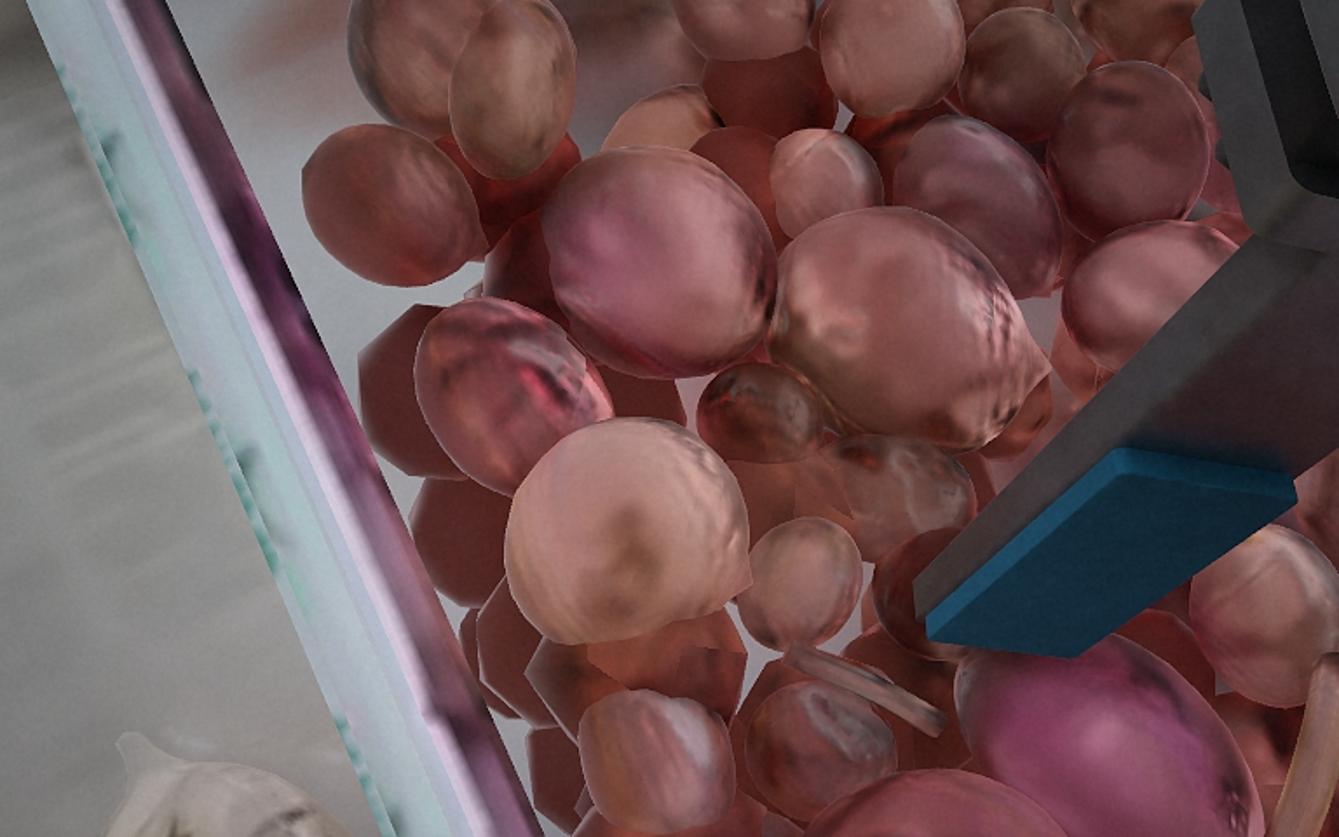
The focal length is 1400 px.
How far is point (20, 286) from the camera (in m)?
0.329
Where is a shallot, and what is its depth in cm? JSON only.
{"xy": [623, 243], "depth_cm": 24.0}
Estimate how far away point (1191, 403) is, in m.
0.136
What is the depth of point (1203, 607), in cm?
25.3
